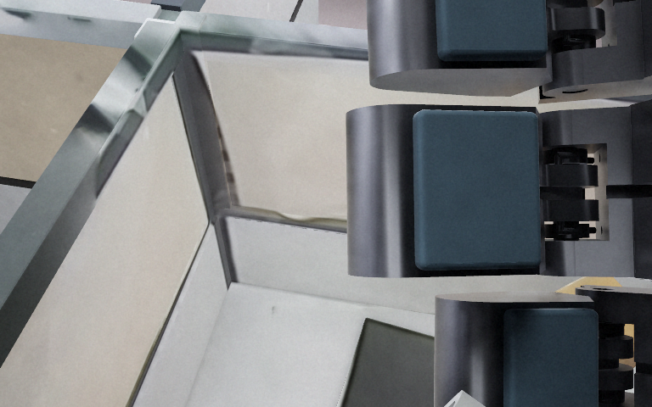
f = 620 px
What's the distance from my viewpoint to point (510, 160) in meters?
0.086
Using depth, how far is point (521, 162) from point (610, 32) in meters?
0.031
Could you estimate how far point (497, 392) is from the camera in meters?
0.098
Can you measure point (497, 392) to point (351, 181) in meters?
0.041
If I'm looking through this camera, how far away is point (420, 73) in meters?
0.088
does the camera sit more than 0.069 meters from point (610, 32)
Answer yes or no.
Yes
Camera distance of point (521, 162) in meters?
0.086
